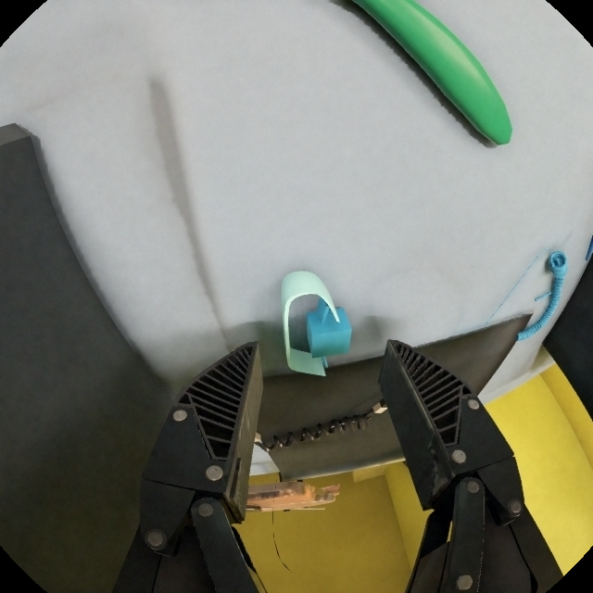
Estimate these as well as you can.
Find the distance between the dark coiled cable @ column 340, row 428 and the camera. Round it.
22 centimeters

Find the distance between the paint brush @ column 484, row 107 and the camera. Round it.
7 centimeters

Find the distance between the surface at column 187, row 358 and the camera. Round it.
15 centimeters

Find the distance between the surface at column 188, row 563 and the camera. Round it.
3 centimeters

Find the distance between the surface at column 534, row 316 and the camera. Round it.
19 centimeters

